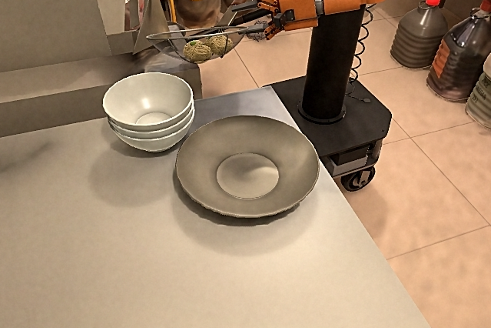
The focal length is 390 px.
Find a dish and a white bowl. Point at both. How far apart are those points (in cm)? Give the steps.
Dish: at (239, 157), depth ≈ 79.9 cm
White bowl: at (141, 108), depth ≈ 82.0 cm
Difference in the image plane ≈ 22.9 cm
Depth difference = 82.0 - 79.9 = 2.1 cm
Straight-line distance = √(difference in the image plane² + depth difference²) = √(22.9² + 2.1²) = 23.0 cm
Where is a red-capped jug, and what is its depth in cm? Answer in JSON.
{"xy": [419, 31], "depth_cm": 231.3}
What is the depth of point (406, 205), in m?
1.765
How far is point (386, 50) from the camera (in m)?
2.629
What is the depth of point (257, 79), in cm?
236.9
